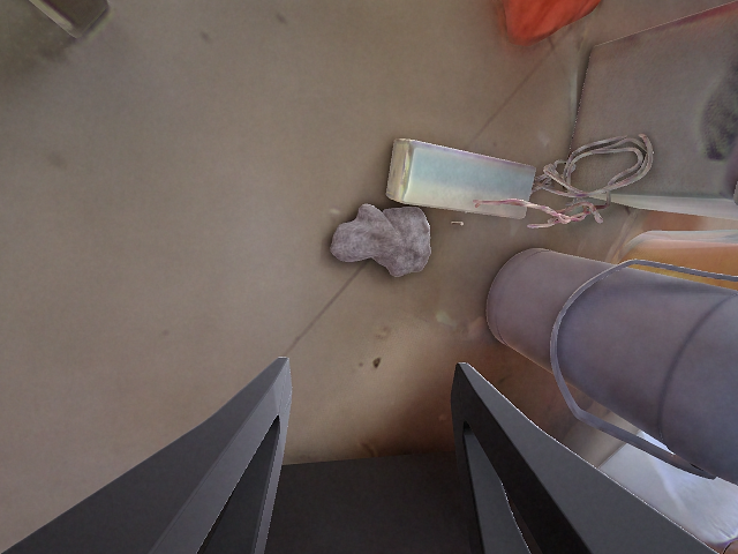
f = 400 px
Question: depth of the pale power strip @ (480, 181)
Options: 225 mm | 435 mm | 116 mm | 60 mm
Answer: 435 mm

Question: whether point (642, 172) is farther from the viewer than the grey-purple container @ (638, 341)
Options: Yes | No
Answer: Yes

Question: Tell me the distance between the camera and point (611, 476).
Options: 463 mm | 743 mm | 289 mm | 180 mm
Answer: 743 mm

Question: Length of the straight line joining the pale power strip @ (480, 181) and the grey-purple container @ (638, 341)?
Options: 214 mm | 135 mm
Answer: 214 mm

Question: What's the range from the camera to the grey cloth @ (411, 232)?
Options: 243 mm | 426 mm
Answer: 426 mm

Question: Estimate depth: point (539, 313).
Options: 918 mm | 456 mm | 647 mm
Answer: 456 mm

Question: Could you check which is nearer to the camera, point (404, 253) or point (638, 485)?
Options: point (638, 485) | point (404, 253)
Answer: point (404, 253)

Question: Let me know the depth of point (315, 509).
Options: 382 mm | 255 mm
Answer: 382 mm

